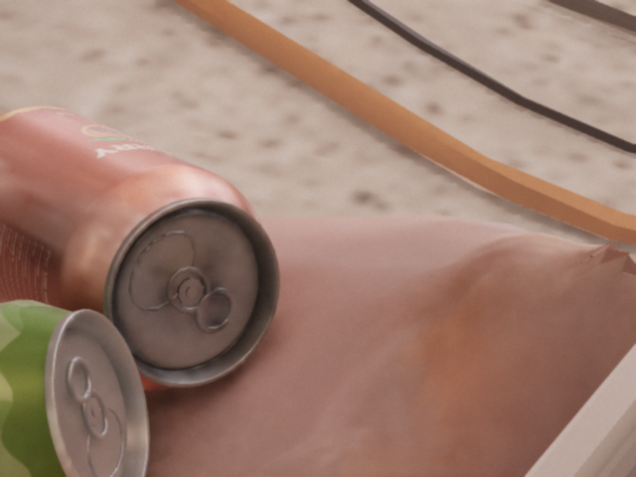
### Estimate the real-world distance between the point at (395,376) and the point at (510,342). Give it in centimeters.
3.3 cm

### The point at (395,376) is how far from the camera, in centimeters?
66.2 cm

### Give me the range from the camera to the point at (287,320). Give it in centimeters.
68.7 cm

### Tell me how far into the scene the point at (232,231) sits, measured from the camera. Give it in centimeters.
66.7 cm

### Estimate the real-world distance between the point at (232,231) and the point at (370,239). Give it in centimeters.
6.6 cm

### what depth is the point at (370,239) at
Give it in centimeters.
72.0 cm

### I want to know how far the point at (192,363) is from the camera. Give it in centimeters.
67.0 cm

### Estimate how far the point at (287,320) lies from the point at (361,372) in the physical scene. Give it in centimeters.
3.6 cm

